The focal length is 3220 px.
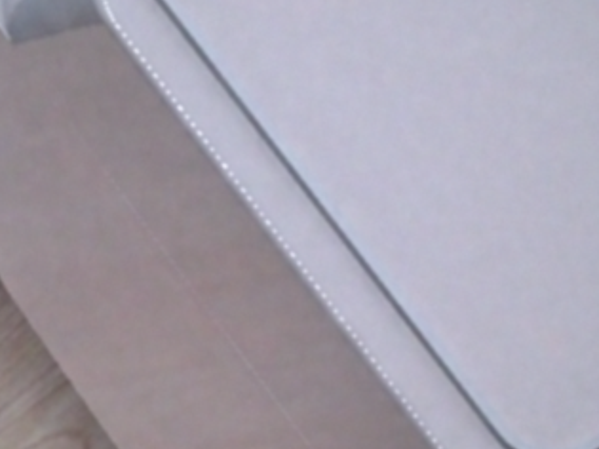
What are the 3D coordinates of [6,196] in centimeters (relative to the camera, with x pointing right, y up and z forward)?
(-5.0, 0.5, 55.0)

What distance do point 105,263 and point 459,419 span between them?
9.6cm

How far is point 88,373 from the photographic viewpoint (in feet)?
1.82

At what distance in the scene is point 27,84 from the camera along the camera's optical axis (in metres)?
0.52

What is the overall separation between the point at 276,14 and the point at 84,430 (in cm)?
14.4

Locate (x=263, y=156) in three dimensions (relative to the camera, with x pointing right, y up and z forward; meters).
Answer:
(-0.005, 0.010, 0.464)

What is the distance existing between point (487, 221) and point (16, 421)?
0.536ft

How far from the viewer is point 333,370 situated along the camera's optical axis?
0.46 meters

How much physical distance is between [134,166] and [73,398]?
12.0cm

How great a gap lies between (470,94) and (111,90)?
0.180 ft

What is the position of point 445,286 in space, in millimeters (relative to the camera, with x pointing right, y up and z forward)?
(21, -9, 456)

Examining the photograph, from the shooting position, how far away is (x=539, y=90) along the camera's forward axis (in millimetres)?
474

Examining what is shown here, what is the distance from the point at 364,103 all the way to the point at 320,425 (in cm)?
4.8

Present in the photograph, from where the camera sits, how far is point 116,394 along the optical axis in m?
0.55

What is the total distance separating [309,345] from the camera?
46.4cm

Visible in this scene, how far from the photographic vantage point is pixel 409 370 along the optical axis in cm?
44.9

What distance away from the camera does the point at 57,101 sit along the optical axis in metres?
0.51

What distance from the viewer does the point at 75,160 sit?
20.16 inches
